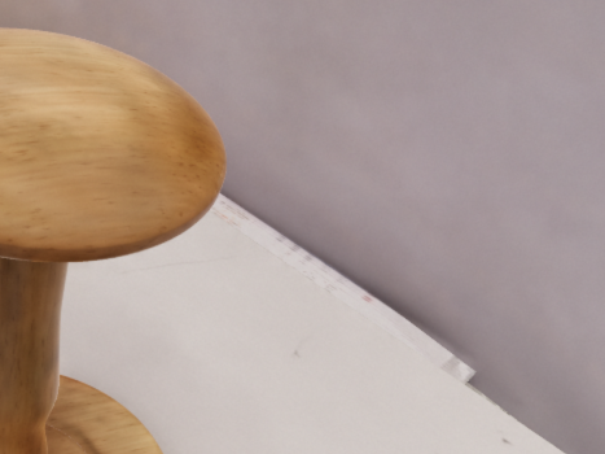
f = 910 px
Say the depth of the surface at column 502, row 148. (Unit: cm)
52.9
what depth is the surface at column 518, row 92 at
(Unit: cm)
51.0
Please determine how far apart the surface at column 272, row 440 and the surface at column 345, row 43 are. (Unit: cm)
24.5
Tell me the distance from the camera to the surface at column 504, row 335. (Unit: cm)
57.4
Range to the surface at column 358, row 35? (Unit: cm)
56.0
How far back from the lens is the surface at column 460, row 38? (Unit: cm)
52.0
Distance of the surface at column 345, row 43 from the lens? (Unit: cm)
56.7
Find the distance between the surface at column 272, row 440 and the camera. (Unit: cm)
48.9
